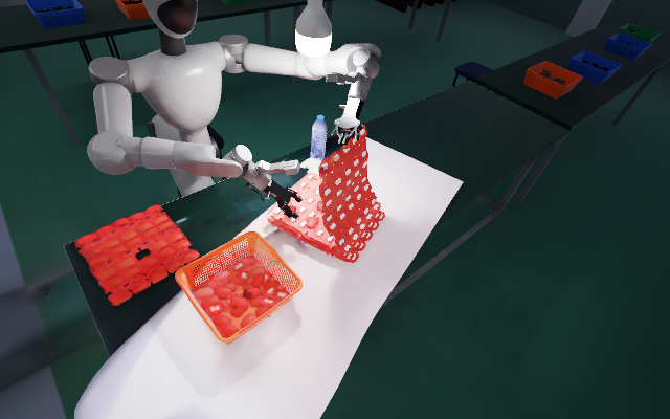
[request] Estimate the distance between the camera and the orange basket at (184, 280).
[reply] 1052 millimetres
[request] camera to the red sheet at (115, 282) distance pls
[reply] 1111 millimetres
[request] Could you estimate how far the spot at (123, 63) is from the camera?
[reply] 1112 millimetres
